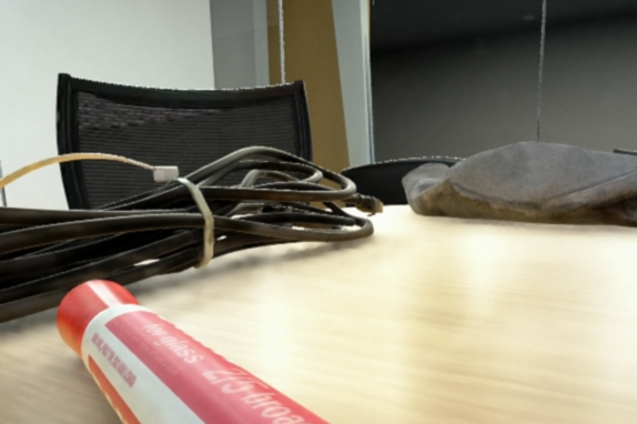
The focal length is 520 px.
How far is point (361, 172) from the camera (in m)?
1.567
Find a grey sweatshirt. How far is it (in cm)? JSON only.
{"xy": [436, 190], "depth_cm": 40.6}
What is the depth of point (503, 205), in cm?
36.8
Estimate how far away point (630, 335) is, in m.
0.131
